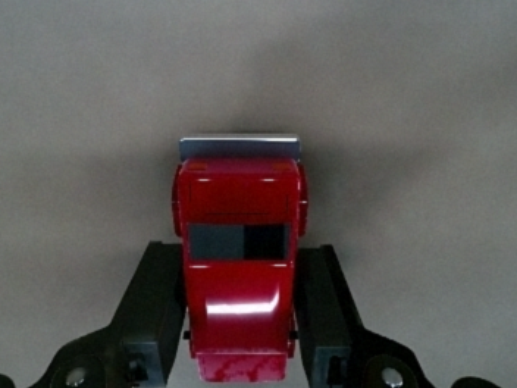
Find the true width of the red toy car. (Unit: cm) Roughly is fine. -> 3 cm
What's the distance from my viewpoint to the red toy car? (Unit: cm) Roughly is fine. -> 10 cm
